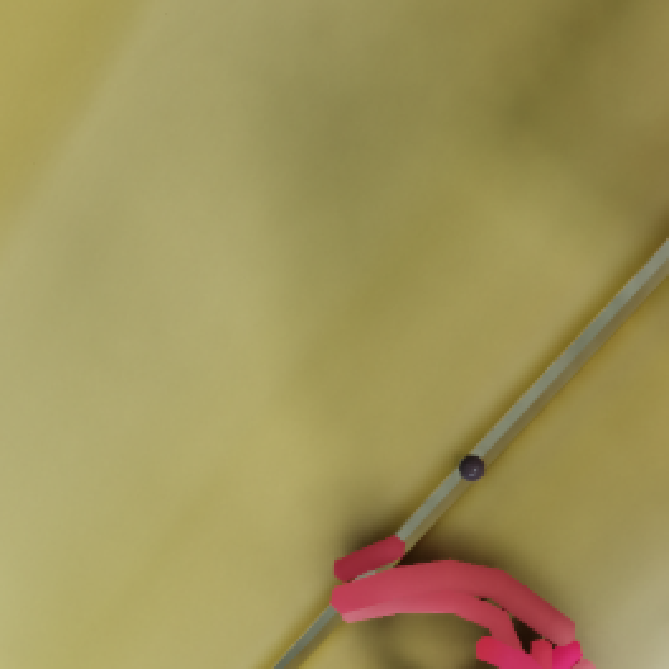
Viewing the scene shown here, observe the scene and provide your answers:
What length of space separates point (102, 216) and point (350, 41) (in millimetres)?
68

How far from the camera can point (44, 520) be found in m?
0.199

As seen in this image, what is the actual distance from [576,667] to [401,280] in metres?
0.088

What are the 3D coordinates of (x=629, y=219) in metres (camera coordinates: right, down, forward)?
(0.055, -0.021, 0.135)

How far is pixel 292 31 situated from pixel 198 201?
0.040 metres

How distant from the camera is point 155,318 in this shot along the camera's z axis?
0.177 m

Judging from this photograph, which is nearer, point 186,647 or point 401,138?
point 401,138

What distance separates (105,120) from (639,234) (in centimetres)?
11.5

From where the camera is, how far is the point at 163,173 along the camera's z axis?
0.170m

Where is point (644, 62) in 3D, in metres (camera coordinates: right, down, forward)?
(0.056, -0.049, 0.130)

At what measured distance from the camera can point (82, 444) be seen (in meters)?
0.191

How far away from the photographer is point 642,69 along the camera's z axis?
13.0 centimetres

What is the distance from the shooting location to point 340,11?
149 millimetres

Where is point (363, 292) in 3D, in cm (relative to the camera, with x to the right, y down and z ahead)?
(0.7, -0.9, 15.7)

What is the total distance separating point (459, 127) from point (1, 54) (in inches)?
4.14

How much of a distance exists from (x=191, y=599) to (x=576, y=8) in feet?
0.506

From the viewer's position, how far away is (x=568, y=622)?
0.498 ft

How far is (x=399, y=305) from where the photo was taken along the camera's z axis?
155mm

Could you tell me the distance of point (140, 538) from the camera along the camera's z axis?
19.0 centimetres
